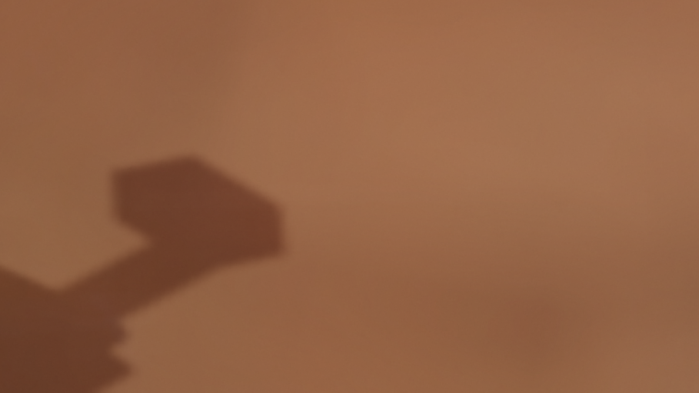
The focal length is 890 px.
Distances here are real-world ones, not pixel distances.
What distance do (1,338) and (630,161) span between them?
0.818ft

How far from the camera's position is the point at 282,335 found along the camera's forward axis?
0.334 meters

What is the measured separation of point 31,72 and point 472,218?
0.179 meters

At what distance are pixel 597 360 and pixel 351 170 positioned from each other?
11.9 cm

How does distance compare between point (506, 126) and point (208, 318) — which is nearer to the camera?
point (208, 318)

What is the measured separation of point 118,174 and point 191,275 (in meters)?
0.048

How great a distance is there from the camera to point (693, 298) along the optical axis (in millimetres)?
347

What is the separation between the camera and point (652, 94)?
36.3 centimetres

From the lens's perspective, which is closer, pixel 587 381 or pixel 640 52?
pixel 587 381

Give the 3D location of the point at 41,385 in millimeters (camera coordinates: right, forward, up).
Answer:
(-111, 324, -68)

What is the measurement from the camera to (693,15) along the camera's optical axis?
371 mm

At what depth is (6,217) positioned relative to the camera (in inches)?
13.21

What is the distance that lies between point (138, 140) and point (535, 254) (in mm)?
160

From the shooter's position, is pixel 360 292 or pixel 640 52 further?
pixel 640 52

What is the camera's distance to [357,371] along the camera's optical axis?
1.092 feet

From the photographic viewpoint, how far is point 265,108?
0.351 m

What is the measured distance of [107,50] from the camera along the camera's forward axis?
1.152 ft

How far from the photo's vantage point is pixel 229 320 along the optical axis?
334 millimetres

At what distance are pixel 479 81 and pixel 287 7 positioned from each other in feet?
0.271

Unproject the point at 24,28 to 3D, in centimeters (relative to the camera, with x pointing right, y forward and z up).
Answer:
(-12.6, 35.0, 6.5)

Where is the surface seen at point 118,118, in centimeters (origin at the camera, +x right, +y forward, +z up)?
(-8.9, 34.6, 3.0)
